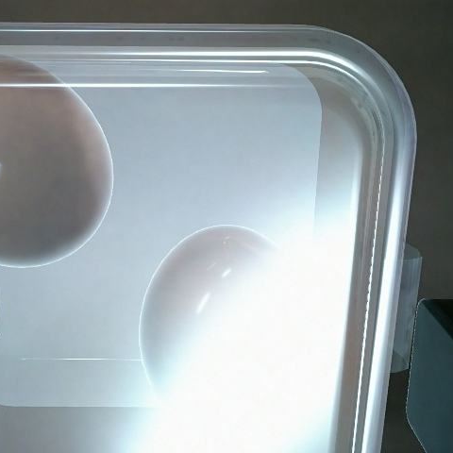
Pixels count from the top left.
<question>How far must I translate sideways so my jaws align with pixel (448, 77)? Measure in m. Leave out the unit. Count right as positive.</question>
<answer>0.072</answer>
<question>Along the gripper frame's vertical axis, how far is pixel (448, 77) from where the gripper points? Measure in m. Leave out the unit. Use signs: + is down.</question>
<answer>-0.036</answer>
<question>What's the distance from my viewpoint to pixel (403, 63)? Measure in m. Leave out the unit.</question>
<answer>0.170</answer>
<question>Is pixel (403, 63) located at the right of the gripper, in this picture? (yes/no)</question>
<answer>Yes.</answer>
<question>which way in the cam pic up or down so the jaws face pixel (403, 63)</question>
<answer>up</answer>
